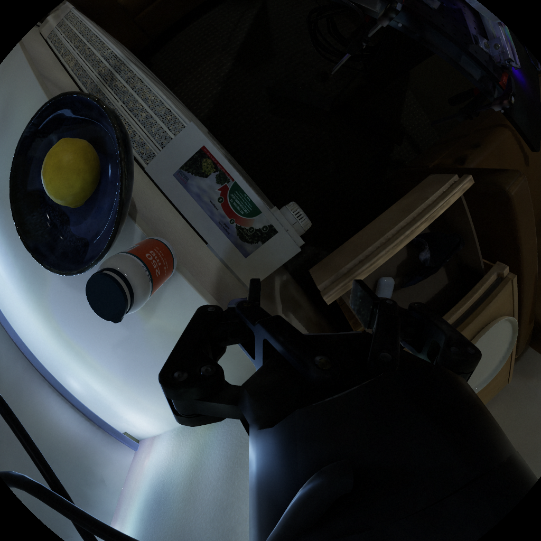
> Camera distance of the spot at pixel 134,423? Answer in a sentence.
The range from the camera to the spot at pixel 134,423 is 14.3 inches.
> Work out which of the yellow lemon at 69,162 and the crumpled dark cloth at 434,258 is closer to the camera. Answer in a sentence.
Of the yellow lemon at 69,162 and the crumpled dark cloth at 434,258, the one in front from the camera's view is the yellow lemon.
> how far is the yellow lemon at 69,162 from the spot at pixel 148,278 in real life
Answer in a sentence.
The Euclidean distance from the spot at pixel 148,278 to the yellow lemon at 69,162 measures 5.4 inches.
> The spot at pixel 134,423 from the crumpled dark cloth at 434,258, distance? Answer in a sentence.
The crumpled dark cloth at 434,258 lies at a distance from the spot at pixel 134,423 of about 28.8 inches.
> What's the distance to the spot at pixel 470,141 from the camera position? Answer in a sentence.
In this image, the depth of the spot at pixel 470,141 is roughly 21.2 inches.
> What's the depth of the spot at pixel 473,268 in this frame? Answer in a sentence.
The image puts the spot at pixel 473,268 at a depth of 17.1 inches.
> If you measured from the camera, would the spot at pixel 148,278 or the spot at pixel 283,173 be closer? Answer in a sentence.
Of the spot at pixel 283,173 and the spot at pixel 148,278, the one nearer the lens is the spot at pixel 148,278.
